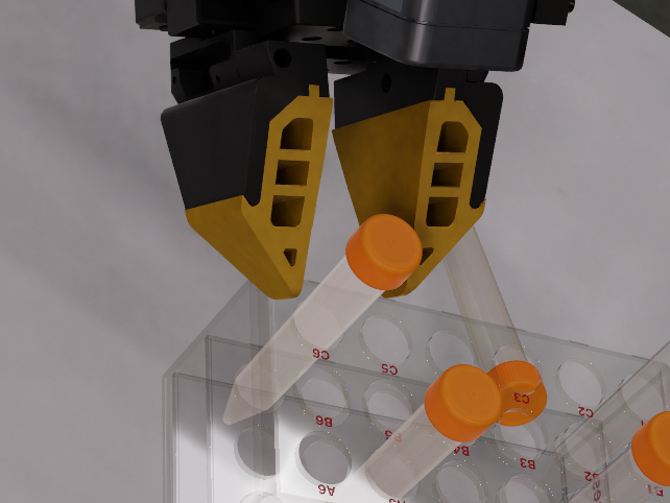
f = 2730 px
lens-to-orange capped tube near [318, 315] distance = 83.5 cm
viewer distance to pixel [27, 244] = 90.6 cm
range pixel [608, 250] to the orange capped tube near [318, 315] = 22.1 cm
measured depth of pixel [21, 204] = 91.3 cm
